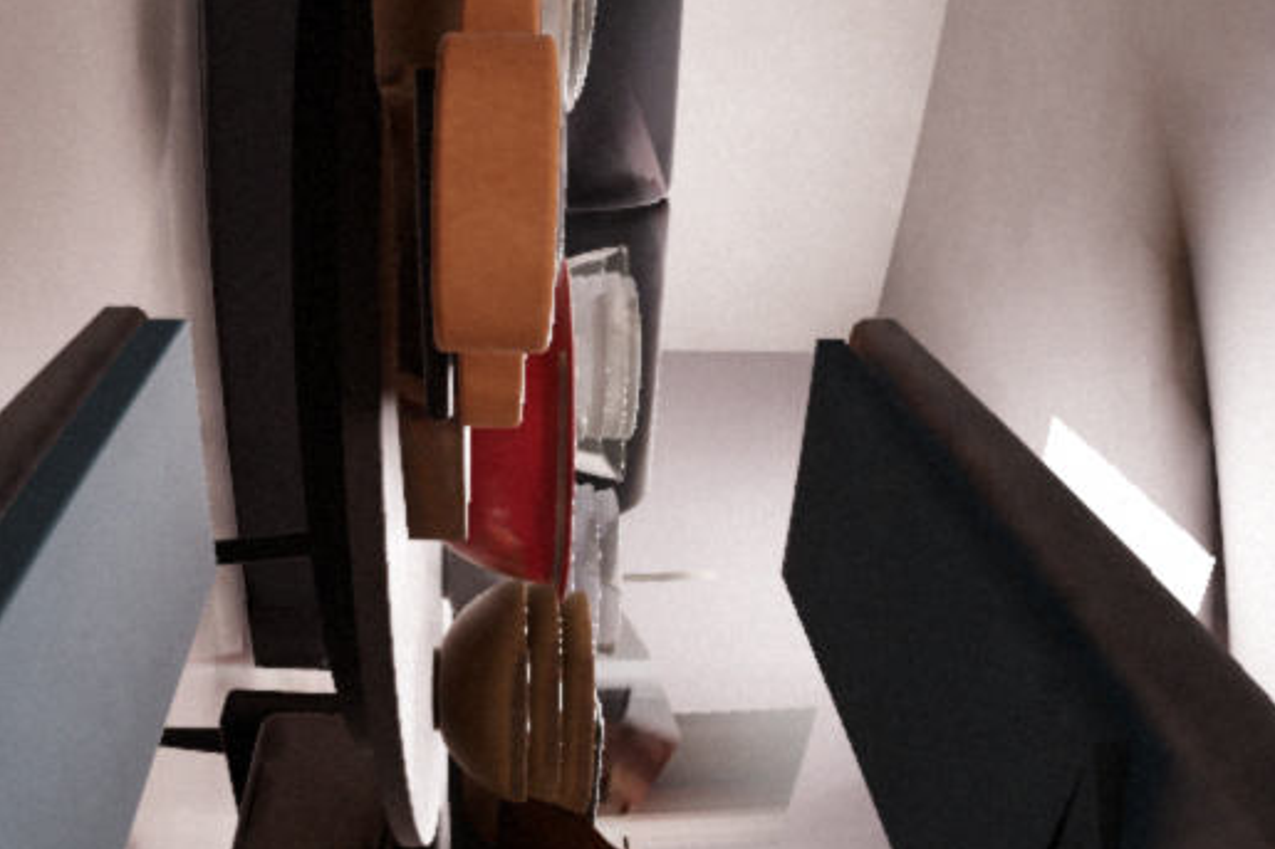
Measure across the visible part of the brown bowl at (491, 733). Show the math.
Real size ~ 10.7 cm
Opposite edges: (479, 597), (479, 784)
Apparent size = 784 - 597 = 187 px
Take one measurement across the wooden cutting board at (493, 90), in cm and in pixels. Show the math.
Real size ~ 1.5 cm
Opposite edges: (436, 90), (559, 90)
Apparent size = 559 - 436 = 123 px
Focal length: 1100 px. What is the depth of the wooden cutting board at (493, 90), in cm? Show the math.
Depth = focal length * real size / apparent size = 1100 * 1.5 / 123 = 13.4 cm
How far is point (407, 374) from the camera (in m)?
0.328
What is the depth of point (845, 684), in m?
0.067
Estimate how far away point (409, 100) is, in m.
0.269
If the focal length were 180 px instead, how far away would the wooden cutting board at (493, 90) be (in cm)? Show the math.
Depth = focal length * real size / apparent size = 180 * 1.5 / 123 = 2.2 cm
